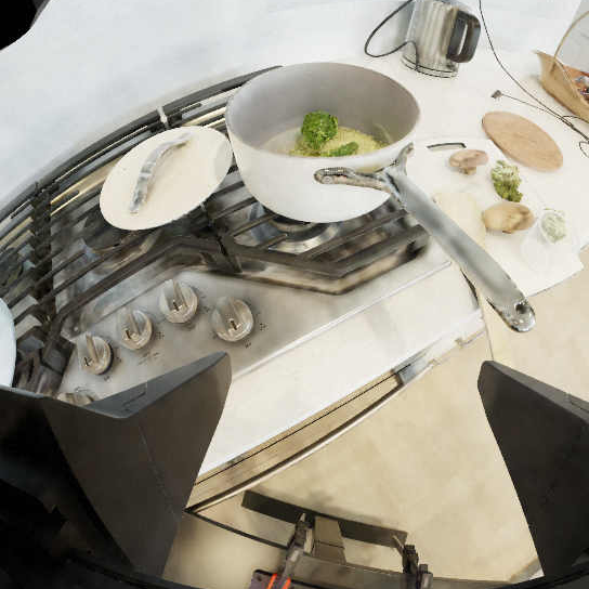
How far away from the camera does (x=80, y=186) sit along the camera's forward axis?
20.89 inches

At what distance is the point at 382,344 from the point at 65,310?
38.9cm

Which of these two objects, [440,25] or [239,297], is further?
[440,25]

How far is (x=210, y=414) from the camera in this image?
0.09 metres

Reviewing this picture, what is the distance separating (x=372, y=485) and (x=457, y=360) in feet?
2.04

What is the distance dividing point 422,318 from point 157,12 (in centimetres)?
65.2

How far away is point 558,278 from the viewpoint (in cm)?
36.0

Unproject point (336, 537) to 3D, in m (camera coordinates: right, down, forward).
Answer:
(0.095, 0.654, 0.727)

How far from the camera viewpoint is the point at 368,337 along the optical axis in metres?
0.36

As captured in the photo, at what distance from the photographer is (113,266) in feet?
1.47

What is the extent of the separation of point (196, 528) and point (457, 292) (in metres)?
0.51

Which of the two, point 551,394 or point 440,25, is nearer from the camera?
point 551,394

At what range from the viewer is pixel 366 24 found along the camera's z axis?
0.58 meters

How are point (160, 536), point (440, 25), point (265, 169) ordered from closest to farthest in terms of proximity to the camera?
point (160, 536), point (265, 169), point (440, 25)

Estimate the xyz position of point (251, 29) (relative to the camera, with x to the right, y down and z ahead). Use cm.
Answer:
(-10.1, -51.9, 51.2)

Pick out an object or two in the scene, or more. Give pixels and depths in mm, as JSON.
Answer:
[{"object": "stove knob", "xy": [172, 304], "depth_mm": 334}, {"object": "white saucepan", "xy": [349, 87], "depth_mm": 371}, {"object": "hob grate", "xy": [230, 264], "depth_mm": 388}, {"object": "brown round trivet", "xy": [519, 139], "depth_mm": 495}, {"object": "cream pan lid", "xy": [186, 169], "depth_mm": 416}]

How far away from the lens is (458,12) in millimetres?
456

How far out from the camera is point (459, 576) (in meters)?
0.85
